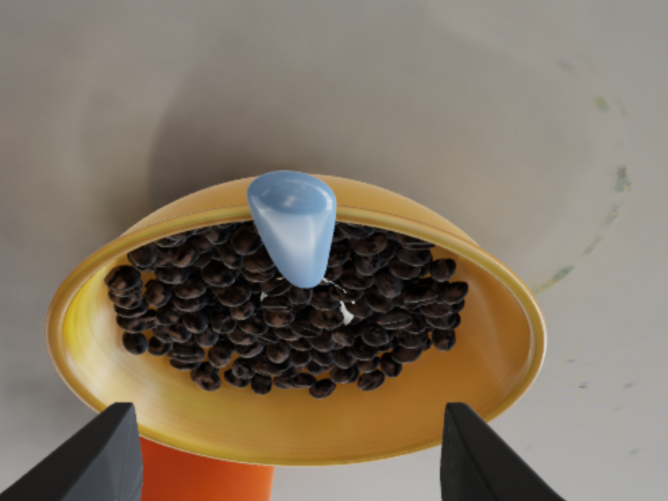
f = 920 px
farther from camera: the spot at pixel column 462, row 481 or the spoon near column 285, row 232?
=> The spoon near column 285, row 232
What's the camera depth reading for the spot at pixel column 103, row 24?
=> 9.6 inches
Between the spot at pixel column 447, row 339 and the spoon near column 285, row 232, what's the distance?
=> 4.7 inches
please estimate depth for the spot at pixel column 336, row 259
=> 10.8 inches
Let me check the distance from the spot at pixel column 336, row 259 to the spot at pixel column 398, row 282.
=> 0.9 inches
Distance of the spot at pixel column 398, row 282 from the lens?
=> 11.3 inches
